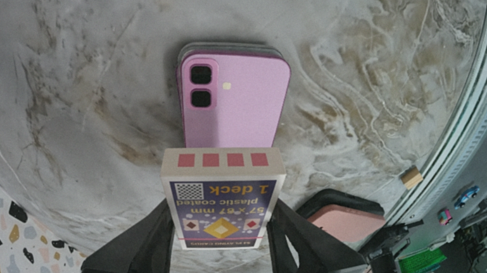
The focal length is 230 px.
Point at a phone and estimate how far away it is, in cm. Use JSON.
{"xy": [236, 84], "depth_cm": 14.0}
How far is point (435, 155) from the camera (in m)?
0.213
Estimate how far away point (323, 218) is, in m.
0.259
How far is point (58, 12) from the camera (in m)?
0.113
